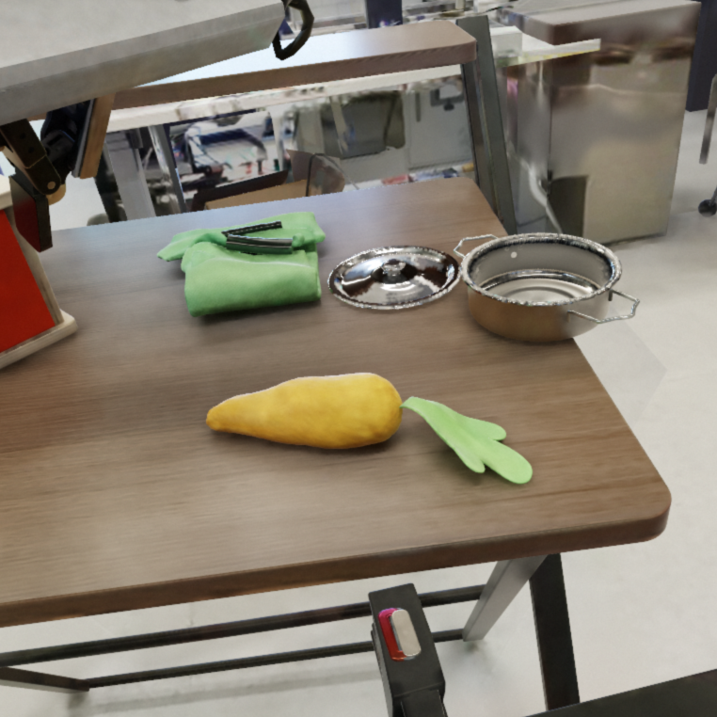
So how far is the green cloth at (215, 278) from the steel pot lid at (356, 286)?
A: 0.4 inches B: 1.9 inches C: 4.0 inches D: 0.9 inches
C: 4.0 inches
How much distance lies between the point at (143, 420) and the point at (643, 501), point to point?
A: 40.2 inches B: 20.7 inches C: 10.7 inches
C: 10.7 inches
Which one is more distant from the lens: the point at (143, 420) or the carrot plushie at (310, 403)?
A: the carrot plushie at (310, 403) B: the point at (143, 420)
B: the point at (143, 420)
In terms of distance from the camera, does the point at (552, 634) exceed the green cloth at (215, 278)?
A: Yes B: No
A: Yes
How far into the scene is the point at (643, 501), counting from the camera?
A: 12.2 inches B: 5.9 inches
A: 12.2 inches
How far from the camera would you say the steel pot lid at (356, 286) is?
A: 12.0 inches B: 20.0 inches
B: 20.0 inches
